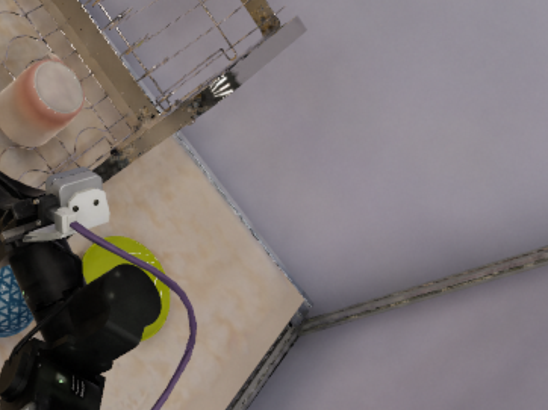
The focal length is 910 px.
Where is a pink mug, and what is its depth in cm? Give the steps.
Pixel: (18, 108)
Opposite edges: (6, 134), (74, 71)
Size in the image = sqrt((74 - 6)^2 + (134 - 71)^2) = 93 px
Actual size: about 11.9 cm
Distance from the camera = focal length * actual size / size in the image = 910 * 11.9 / 93 = 116.4 cm
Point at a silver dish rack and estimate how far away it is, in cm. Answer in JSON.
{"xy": [218, 88], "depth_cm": 91.2}
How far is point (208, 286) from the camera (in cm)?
138.3
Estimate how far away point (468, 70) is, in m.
1.146
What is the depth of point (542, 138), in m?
1.149
